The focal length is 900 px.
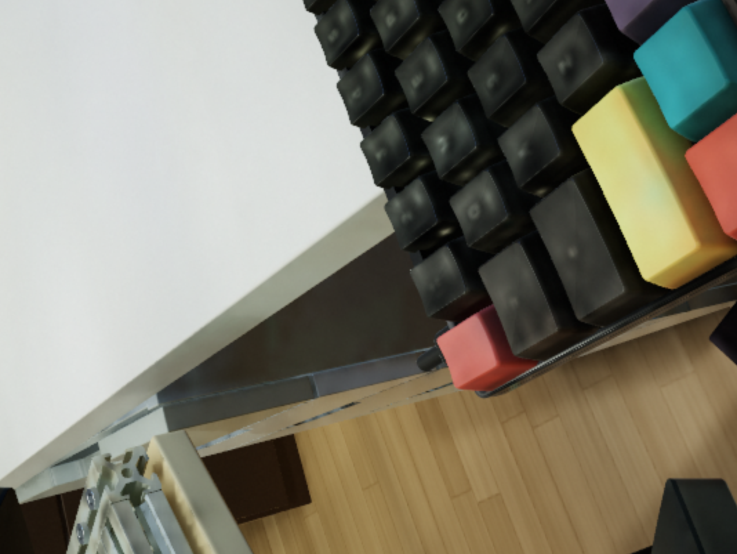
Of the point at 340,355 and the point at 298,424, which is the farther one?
the point at 298,424

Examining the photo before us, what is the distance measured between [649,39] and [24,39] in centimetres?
48.5

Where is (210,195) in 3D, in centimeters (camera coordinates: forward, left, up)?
(39.1, 6.8, 3.5)

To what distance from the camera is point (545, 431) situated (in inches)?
49.02

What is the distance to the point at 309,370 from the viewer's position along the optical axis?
0.607 meters

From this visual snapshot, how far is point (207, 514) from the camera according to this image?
0.423 metres

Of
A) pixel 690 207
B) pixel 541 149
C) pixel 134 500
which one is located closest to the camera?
pixel 690 207

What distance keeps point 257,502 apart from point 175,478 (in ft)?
4.210

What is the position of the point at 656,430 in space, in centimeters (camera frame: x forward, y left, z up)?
(109.8, -35.5, -18.9)

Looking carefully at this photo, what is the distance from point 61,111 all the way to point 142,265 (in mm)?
132

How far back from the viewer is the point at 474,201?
0.703ft

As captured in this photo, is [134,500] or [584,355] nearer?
[134,500]

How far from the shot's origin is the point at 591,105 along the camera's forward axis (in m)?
0.196

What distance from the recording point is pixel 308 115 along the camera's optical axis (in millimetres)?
325

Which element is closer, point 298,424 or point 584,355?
point 298,424

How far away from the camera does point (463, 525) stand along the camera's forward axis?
1.404 m

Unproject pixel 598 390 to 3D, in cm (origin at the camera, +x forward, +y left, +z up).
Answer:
(116.4, -30.0, -14.8)

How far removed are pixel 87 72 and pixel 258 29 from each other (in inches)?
7.11

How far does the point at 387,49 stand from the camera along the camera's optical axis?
23.3 centimetres

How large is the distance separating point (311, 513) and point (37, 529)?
1.716 feet

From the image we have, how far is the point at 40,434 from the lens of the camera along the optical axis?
0.622 metres

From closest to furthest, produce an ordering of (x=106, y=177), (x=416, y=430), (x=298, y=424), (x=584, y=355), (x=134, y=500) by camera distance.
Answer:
(x=134, y=500) → (x=106, y=177) → (x=298, y=424) → (x=584, y=355) → (x=416, y=430)

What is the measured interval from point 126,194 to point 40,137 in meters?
0.132
